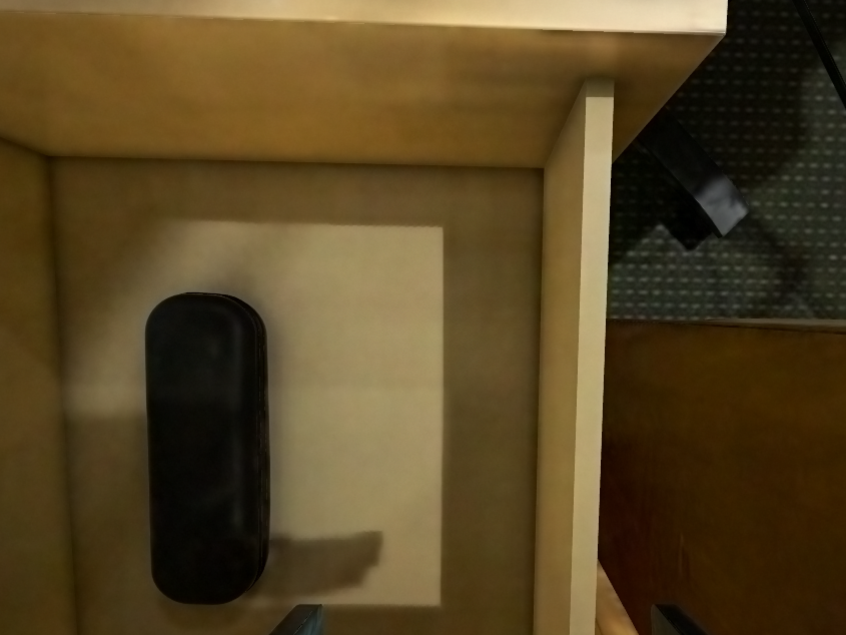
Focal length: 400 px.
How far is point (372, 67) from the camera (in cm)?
15.7
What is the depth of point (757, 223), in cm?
80.1
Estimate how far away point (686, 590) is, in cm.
31.6
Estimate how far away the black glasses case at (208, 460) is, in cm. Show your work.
Physical span ≈ 17.8 cm
Opposite edges: (204, 292), (212, 604)
Span in pixels = sqrt((212 - 204)^2 + (604 - 292)^2) = 312 px
Distance from the camera = focal length * physical span / span in pixels = 400 * 17.8 / 312 = 22.8 cm
